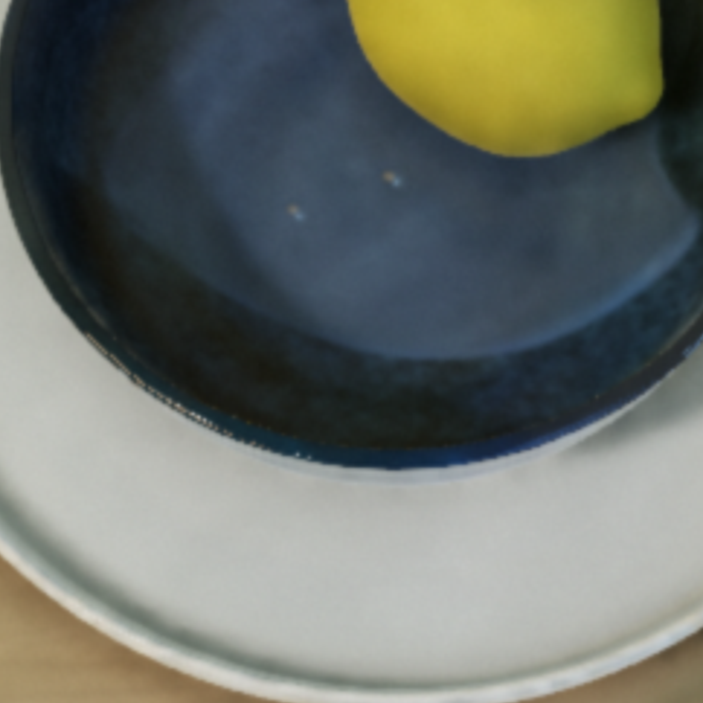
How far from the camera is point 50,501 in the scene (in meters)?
1.243

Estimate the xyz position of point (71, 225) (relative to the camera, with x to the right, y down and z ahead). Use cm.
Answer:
(-6.6, -3.0, 123.8)

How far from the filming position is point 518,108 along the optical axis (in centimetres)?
122.2

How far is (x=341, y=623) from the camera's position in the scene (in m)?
1.230

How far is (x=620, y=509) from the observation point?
124.1cm

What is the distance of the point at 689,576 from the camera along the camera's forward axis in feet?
4.048

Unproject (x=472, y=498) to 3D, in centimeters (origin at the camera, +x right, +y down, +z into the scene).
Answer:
(2.9, 3.5, 124.3)

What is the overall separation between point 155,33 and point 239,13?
0.022 metres

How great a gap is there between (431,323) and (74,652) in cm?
11.5

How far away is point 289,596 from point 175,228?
3.70 inches

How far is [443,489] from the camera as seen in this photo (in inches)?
48.97

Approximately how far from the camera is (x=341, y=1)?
1.278 m

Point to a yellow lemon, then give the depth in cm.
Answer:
[530,74], 121.6 cm

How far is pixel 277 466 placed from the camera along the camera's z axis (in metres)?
1.201
